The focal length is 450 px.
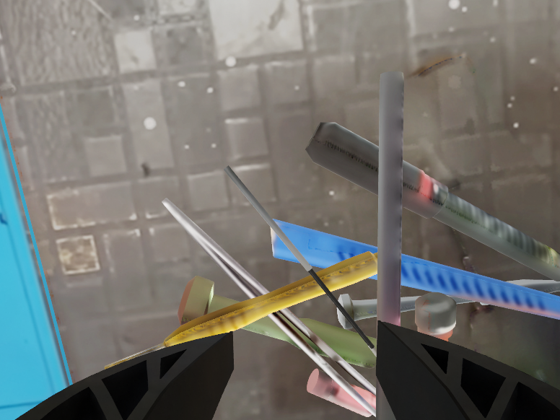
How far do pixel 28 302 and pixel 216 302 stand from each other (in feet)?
0.262

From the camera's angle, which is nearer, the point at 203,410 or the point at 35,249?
the point at 203,410

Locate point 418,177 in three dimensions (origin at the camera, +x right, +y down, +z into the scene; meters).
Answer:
(0.052, -0.012, 0.165)

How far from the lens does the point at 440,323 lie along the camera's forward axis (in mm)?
161

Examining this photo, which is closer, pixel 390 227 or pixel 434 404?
pixel 434 404

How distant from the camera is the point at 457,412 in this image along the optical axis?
0.230 feet

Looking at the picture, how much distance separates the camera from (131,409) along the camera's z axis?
3.63 inches

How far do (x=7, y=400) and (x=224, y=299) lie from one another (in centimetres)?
10.7

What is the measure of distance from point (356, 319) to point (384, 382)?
7.0 cm

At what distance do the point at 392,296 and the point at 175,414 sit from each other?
0.315 feet

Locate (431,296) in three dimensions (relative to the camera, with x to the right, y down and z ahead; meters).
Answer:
(0.057, 0.033, 0.167)

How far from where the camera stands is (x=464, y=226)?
6.72 inches

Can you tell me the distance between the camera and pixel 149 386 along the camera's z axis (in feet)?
0.264

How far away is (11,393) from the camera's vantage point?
198mm

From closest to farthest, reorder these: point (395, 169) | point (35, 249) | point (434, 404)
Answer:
1. point (434, 404)
2. point (395, 169)
3. point (35, 249)

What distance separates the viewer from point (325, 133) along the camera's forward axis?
162 mm

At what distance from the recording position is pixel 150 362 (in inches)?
3.68
